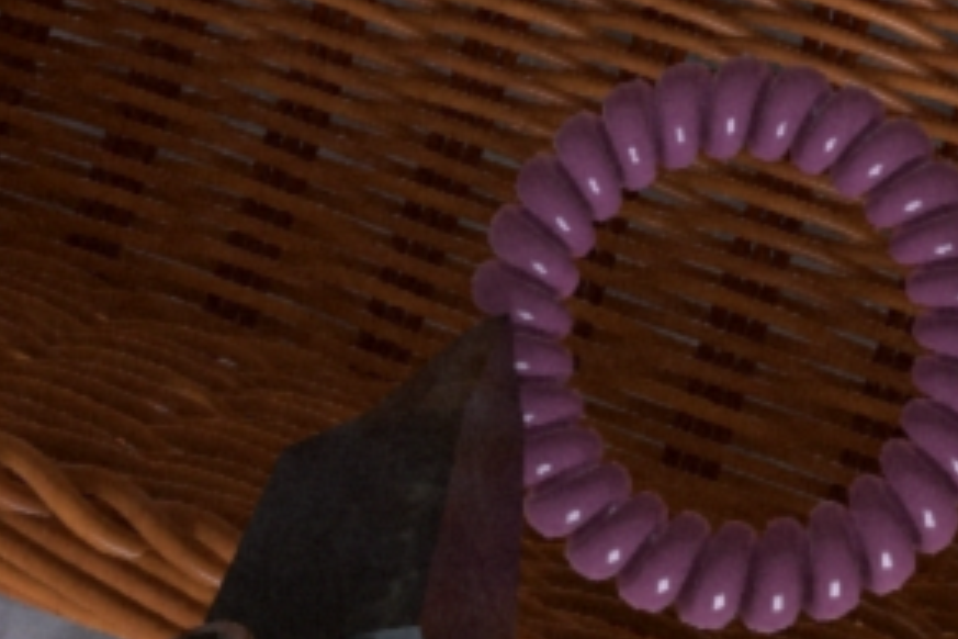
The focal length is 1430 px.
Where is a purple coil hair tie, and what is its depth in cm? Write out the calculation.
Position in the image: (590, 156)
Edges: (688, 63), (818, 618)
Span in pixels = sqrt((818 - 688)**2 + (618 - 63)**2) = 570 px
True span ~ 5.4 cm
Distance = focal length * true span / span in pixels = 1430 * 5.4 / 570 = 13.5 cm
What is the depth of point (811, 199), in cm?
21.0
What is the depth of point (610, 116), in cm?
13.8
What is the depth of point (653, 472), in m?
0.203
